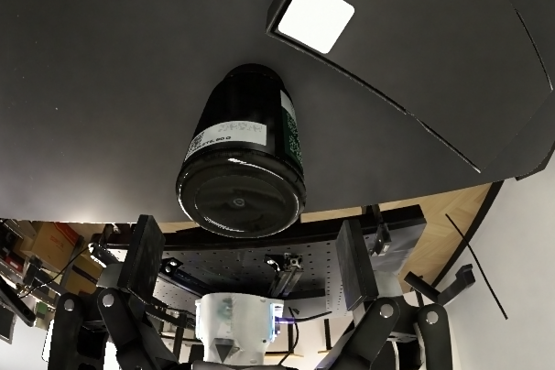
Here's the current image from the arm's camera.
### gripper pushed 20 millimetres where it points... still short of point (429, 116)?
yes

### How far off is point (38, 48) from the hand's fingertips in mm? Number only.
256

### Horizontally speaking, is point (429, 116) right of the tool tip?
yes

